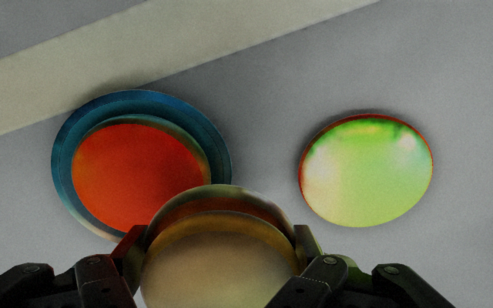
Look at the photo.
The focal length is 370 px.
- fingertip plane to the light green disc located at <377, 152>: 29 mm.
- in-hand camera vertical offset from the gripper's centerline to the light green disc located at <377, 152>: Up by 38 mm.
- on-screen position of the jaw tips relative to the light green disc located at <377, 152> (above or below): Below.
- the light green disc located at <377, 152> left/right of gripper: Right.
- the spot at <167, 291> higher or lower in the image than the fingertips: Lower.
